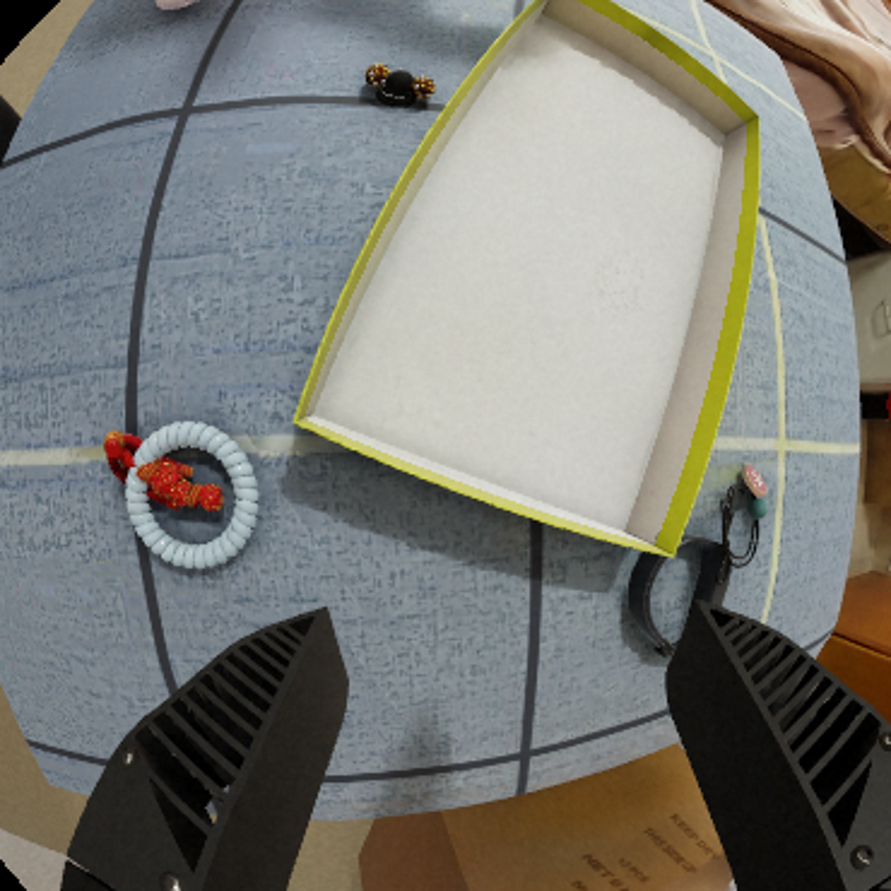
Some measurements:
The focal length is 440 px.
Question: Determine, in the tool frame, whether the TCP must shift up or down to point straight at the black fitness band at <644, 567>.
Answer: down

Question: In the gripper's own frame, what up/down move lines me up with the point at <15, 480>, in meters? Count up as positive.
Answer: 0.015

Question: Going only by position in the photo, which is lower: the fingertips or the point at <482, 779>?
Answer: the point at <482, 779>

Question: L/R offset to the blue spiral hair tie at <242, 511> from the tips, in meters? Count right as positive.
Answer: -0.095

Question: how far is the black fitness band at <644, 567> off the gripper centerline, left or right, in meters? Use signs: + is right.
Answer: 0.069

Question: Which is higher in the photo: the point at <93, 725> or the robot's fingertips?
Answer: the robot's fingertips

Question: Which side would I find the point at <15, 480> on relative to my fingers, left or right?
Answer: left

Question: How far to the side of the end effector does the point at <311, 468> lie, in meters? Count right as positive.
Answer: -0.072

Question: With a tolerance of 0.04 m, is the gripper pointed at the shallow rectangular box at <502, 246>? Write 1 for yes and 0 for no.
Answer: 0

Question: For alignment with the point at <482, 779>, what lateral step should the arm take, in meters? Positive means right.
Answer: -0.008

